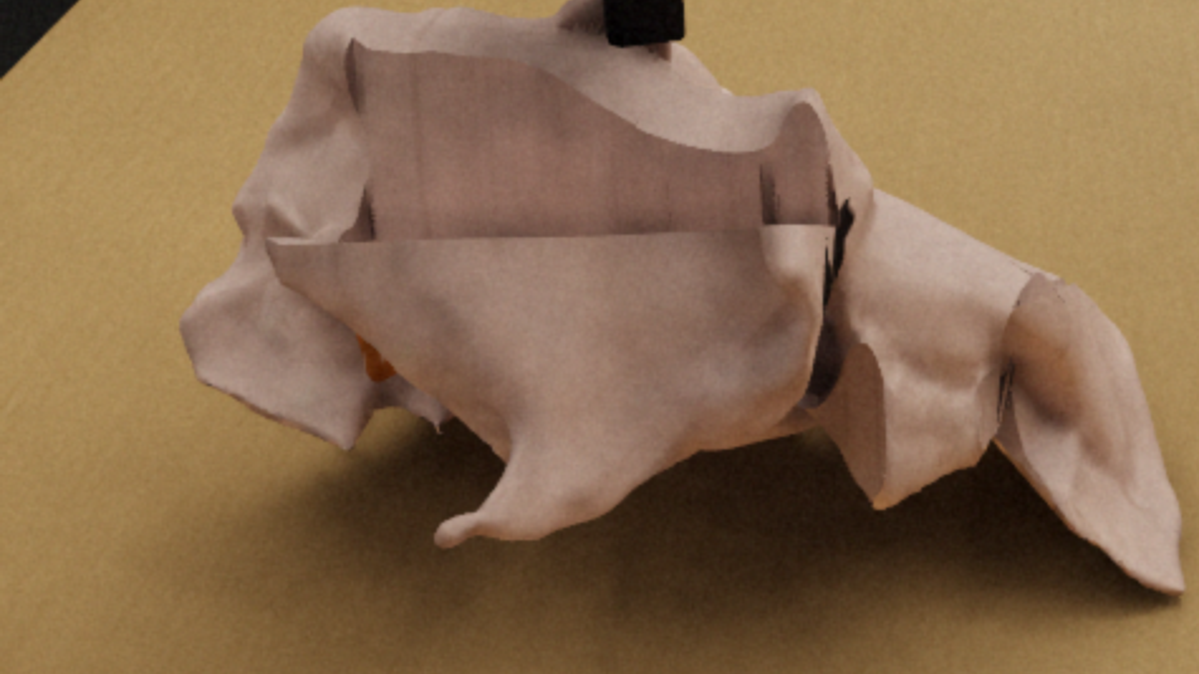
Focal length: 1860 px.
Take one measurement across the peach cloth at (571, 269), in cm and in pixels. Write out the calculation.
Physical size ≈ 23.6 cm
Opposite edges: (240, 247), (1095, 304)
Size in the image = sqrt((1095 - 240)^2 + (304 - 247)^2) = 857 px
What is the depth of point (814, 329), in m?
0.449
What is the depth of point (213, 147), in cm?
82.3
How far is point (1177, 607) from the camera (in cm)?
55.6
